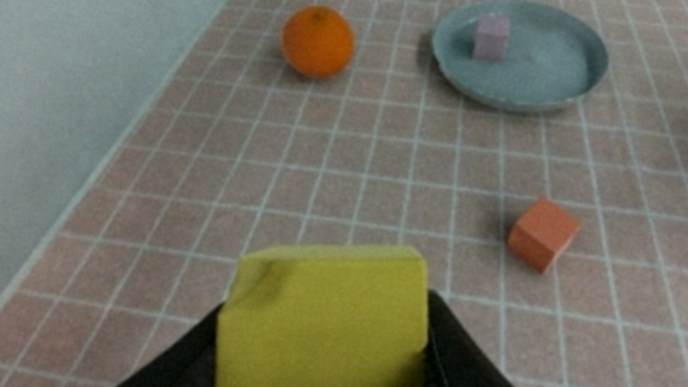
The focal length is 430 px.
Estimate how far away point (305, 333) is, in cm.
6.9
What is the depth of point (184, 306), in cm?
30.1
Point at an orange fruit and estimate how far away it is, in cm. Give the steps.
Position in the image: (317, 40)
Opposite edges: (292, 15), (344, 67)
Size in the image = √((344 − 292)² + (67 − 15)²) = 74 px
True size ≈ 7.2 cm
Distance from the camera = focal length × true size ÷ size in the image = 430 × 7.2 ÷ 74 = 41.8 cm
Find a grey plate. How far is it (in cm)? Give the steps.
Position in the image: (535, 55)
Opposite edges: (432, 46), (609, 64)
Size in the image = √((609 − 432)² + (64 − 46)²) = 178 px
True size ≈ 18.2 cm
Distance from the camera = focal length × true size ÷ size in the image = 430 × 18.2 ÷ 178 = 44.0 cm
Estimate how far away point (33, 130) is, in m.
0.320
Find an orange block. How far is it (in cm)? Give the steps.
Position in the image: (545, 229)
Opposite edges: (522, 258), (561, 209)
Size in the image = √((561 − 522)² + (258 − 209)²) = 63 px
True size ≈ 4.7 cm
Distance from the camera = focal length × true size ÷ size in the image = 430 × 4.7 ÷ 63 = 32.1 cm
